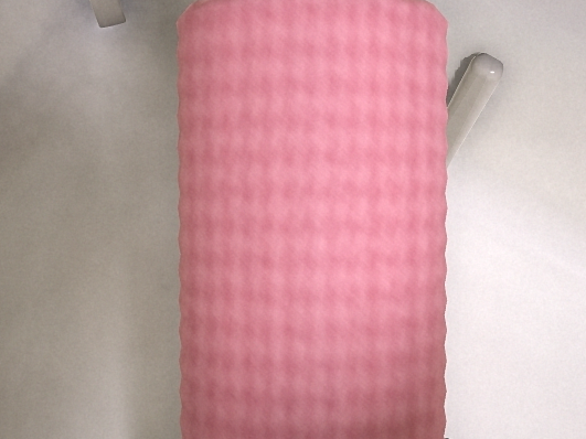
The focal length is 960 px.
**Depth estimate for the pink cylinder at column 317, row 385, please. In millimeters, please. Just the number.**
74

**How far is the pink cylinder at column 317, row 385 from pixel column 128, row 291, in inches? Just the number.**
3.0

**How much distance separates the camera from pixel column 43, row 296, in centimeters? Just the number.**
14.6

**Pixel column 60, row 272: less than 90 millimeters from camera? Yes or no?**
no

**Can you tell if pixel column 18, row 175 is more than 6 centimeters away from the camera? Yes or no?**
yes

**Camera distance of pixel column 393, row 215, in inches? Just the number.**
2.9

